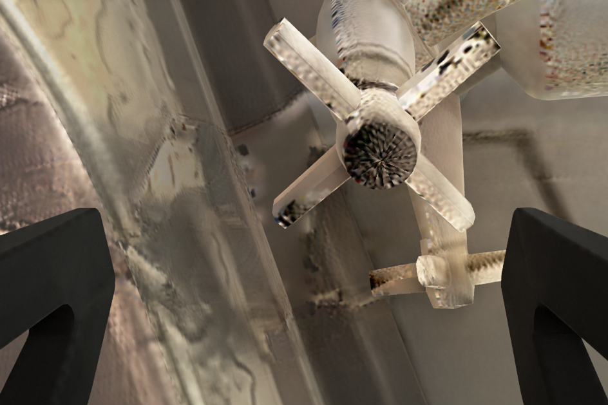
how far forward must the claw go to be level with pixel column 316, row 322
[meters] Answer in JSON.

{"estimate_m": 0.114}

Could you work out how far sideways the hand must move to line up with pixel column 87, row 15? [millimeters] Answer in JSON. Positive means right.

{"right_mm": -78}

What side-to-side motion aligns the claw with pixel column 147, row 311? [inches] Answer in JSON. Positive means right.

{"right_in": -1.9}

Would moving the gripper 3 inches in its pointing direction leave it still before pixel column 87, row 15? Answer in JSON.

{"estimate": true}

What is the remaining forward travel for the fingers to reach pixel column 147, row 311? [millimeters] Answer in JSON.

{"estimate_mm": 54}

